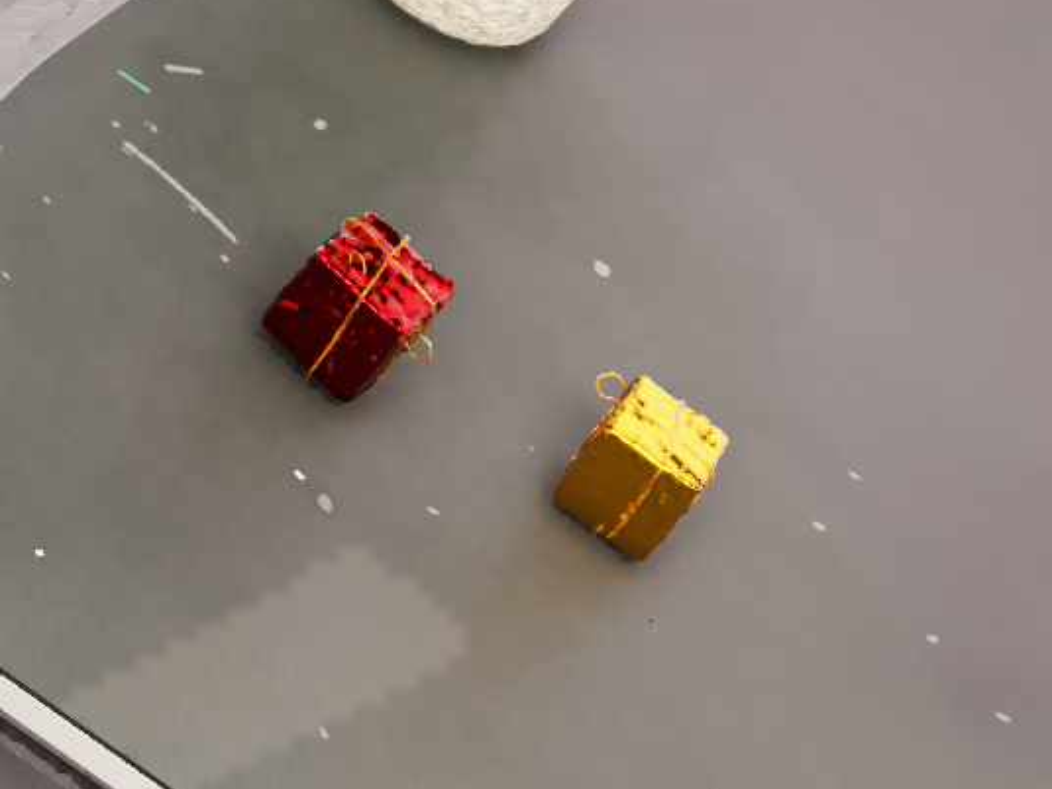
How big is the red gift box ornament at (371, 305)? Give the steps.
Real span ≈ 4.5 cm
Endpoints: (308, 369), (420, 257)
Span in pixels = √((420 − 308)² + (369 − 257)²) = 158 px
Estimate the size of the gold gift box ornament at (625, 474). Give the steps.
Real span ≈ 4.4 cm
Endpoints: (592, 527), (674, 398)
Span in pixels = √((674 − 592)² + (527 − 398)²) = 153 px
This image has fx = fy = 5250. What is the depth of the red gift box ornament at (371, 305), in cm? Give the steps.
Depth = focal length × real span ÷ span in pixels = 5250 × 4.5 ÷ 158 = 149.5 cm
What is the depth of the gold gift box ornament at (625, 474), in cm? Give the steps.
Depth = focal length × real span ÷ span in pixels = 5250 × 4.4 ÷ 153 = 151.0 cm
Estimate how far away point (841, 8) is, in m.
1.77
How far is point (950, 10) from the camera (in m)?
1.80
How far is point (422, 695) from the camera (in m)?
1.41
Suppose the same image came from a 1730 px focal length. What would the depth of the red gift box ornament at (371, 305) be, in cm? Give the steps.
Depth = focal length × real span ÷ span in pixels = 1730 × 4.5 ÷ 158 = 49.3 cm
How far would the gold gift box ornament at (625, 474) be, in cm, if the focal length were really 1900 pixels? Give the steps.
Depth = focal length × real span ÷ span in pixels = 1900 × 4.4 ÷ 153 = 54.6 cm
